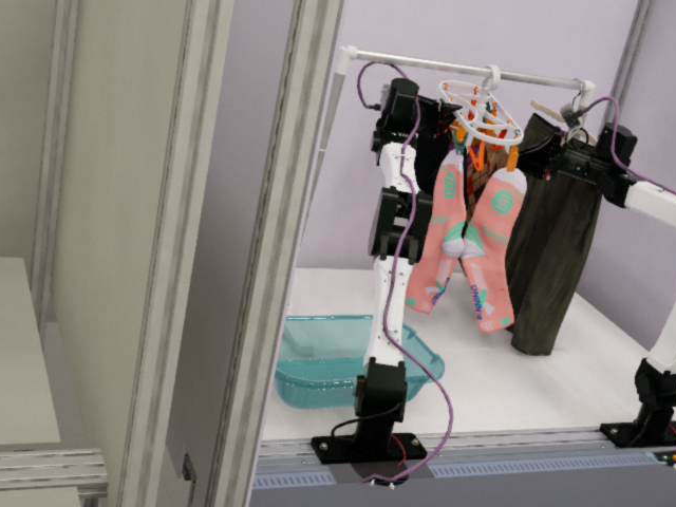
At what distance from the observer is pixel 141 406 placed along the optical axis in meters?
1.195

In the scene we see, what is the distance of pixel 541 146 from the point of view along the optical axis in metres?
2.066

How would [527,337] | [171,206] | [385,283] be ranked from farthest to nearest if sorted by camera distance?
[527,337] > [385,283] > [171,206]

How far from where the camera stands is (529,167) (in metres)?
2.088

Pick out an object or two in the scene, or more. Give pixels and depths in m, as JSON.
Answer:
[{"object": "pink sock", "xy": [450, 199], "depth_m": 2.134}, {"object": "white clip hanger", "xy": [462, 135], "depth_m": 2.109}]

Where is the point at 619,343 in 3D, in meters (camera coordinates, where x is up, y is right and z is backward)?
(-0.216, 0.673, -2.401)

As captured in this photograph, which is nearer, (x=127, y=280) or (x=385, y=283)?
(x=127, y=280)

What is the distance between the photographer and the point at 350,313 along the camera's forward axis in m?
2.263

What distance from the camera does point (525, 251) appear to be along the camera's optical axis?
2304 millimetres

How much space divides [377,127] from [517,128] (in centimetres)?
31.8

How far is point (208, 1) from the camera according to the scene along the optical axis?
1.022m

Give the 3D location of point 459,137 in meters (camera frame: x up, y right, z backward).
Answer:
(0.243, 0.256, -2.112)

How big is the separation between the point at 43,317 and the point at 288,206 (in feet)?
4.017

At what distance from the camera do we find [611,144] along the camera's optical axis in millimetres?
2018

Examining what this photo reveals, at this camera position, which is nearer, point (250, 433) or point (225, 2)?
point (225, 2)

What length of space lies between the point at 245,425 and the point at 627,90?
1.647 metres

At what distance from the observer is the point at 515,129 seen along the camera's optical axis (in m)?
2.096

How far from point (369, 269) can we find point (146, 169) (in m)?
1.220
